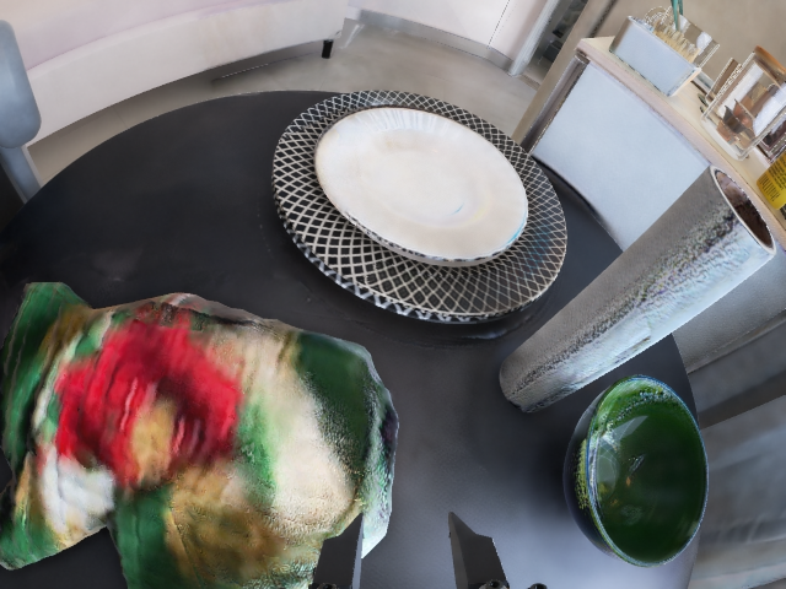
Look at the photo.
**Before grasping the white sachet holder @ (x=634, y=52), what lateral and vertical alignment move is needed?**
Right by 0.242 metres and up by 0.350 metres

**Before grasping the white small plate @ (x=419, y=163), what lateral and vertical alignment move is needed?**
Right by 0.019 metres and up by 0.222 metres

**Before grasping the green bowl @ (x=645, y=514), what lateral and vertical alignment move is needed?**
Right by 0.186 metres and down by 0.067 metres

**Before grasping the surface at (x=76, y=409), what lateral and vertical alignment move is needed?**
Left by 0.204 metres and up by 0.028 metres

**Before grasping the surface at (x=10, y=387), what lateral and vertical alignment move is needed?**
Left by 0.269 metres and up by 0.036 metres

